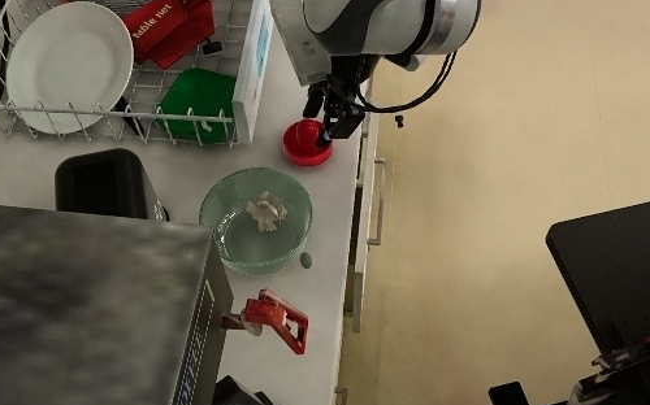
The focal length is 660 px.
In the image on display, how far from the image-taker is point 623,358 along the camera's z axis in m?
0.735

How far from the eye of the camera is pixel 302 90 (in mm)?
1053

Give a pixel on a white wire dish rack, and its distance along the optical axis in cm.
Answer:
(259,29), 95.1 cm

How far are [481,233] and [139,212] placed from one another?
4.282ft

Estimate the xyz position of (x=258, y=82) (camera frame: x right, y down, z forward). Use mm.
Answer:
(-100, -177, 970)

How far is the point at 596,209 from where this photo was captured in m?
1.913

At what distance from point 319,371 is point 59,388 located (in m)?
0.486

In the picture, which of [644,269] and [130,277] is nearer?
[130,277]

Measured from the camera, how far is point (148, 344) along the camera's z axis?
1.198 ft

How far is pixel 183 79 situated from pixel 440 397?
102.9cm

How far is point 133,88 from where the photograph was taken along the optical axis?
1054 mm

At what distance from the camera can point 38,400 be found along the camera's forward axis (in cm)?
34.8

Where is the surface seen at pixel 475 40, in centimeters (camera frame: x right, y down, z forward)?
(50.1, -54.3, 227.7)

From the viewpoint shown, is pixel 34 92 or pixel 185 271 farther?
pixel 34 92

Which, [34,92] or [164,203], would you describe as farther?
[34,92]

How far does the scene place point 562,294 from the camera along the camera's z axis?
177.4 centimetres

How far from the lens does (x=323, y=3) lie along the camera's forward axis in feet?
2.047

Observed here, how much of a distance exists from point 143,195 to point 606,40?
6.387 feet
